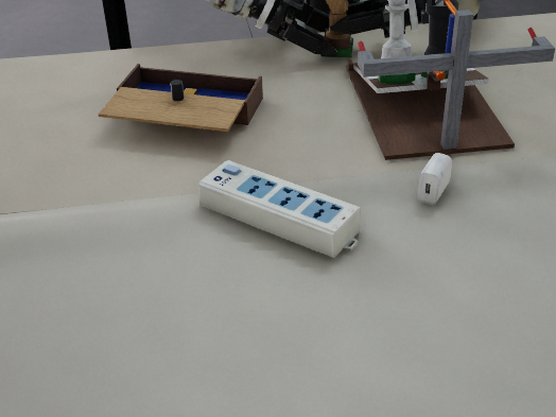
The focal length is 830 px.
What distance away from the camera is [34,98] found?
1135 mm

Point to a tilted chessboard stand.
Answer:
(424, 114)

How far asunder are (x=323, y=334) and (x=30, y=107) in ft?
1.880

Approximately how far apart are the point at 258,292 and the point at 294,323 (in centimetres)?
5.6

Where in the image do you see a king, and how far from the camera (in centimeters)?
(396,3), 101.8 centimeters

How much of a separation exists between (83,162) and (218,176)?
0.633 ft

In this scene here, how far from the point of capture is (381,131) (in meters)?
1.031

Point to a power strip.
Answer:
(284,202)

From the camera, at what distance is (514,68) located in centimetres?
117.3

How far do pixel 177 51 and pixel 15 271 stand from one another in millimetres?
511

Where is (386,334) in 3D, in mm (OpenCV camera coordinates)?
(100, 116, 754)

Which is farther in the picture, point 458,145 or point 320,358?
point 458,145

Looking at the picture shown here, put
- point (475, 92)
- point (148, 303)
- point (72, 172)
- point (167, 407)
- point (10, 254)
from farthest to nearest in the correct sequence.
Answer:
1. point (475, 92)
2. point (72, 172)
3. point (10, 254)
4. point (148, 303)
5. point (167, 407)

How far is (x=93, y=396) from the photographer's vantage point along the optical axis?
0.704 m

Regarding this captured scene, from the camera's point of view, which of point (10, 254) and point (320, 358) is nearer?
point (320, 358)

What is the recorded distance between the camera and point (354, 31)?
1181mm

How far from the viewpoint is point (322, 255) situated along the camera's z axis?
849 mm

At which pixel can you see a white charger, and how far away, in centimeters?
[434,176], 89.1 centimeters

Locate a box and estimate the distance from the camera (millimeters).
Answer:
(139, 96), 1063 millimeters

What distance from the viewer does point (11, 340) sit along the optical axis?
762 mm

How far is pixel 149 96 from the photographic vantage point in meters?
1.062

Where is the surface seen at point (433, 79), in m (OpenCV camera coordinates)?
(0.193, -0.161, 1.031)
